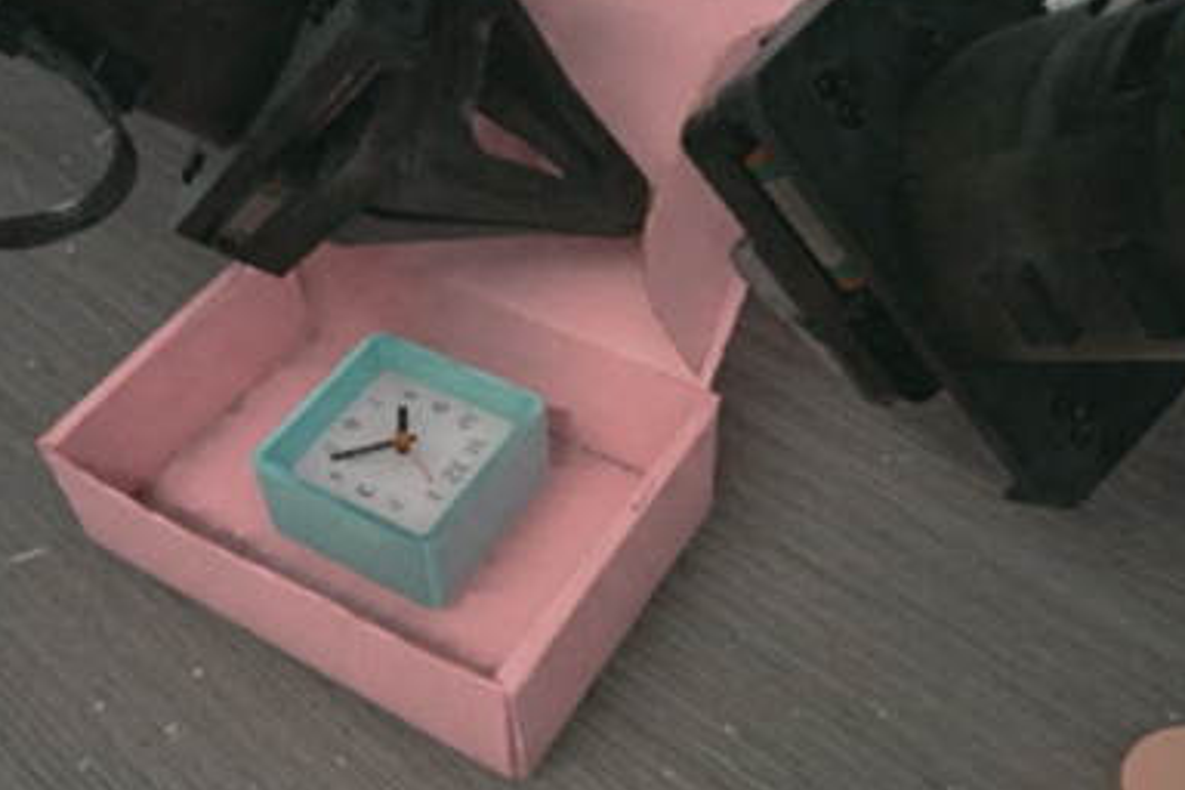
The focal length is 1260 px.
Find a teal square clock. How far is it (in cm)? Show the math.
Location: (452, 433)
Endpoints: (299, 406), (512, 518)
Size in pixels = √((512 - 299)² + (518 - 406)²) = 241 px
Physical size ≈ 6.7 cm
Depth = focal length · physical size / size in pixels = 1260 · 6.7 / 241 = 35.0 cm
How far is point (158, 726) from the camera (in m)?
0.32
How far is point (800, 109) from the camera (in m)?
0.21
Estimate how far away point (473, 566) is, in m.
0.34
